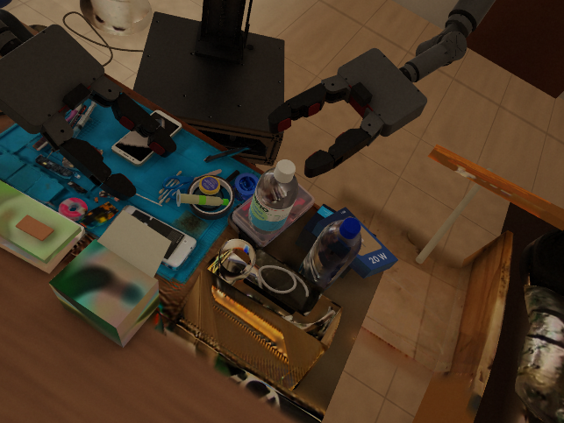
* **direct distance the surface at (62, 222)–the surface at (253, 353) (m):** 0.399
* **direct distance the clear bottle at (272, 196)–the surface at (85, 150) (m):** 0.349
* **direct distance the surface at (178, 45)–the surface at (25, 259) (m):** 1.105
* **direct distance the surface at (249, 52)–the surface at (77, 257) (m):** 1.239
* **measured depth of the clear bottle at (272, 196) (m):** 0.703
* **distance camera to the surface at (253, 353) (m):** 0.716
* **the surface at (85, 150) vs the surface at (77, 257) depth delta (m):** 0.126
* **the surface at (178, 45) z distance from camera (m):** 1.586
